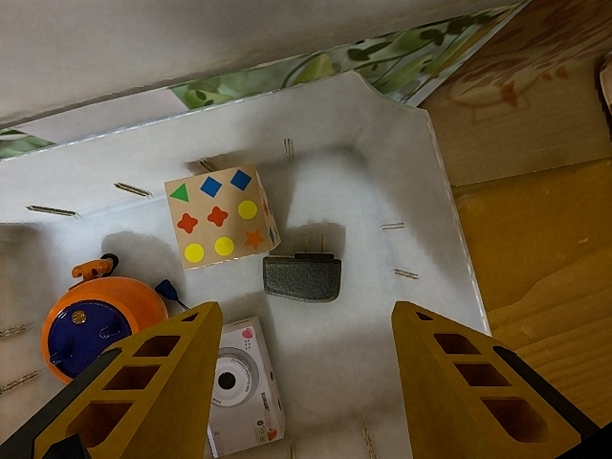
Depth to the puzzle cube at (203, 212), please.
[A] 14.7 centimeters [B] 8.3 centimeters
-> [A] 14.7 centimeters
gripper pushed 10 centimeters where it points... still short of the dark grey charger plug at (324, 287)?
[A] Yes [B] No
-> [B] No
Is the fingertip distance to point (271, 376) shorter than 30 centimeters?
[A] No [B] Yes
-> [B] Yes
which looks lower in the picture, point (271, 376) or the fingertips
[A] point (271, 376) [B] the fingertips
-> [A] point (271, 376)
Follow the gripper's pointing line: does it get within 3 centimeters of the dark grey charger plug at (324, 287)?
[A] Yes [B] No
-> [B] No
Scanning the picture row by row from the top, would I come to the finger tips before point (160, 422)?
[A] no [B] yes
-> [B] yes
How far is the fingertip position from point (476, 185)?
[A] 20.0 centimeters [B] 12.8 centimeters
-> [A] 20.0 centimeters
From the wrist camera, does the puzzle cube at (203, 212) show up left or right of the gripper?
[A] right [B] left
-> [B] left
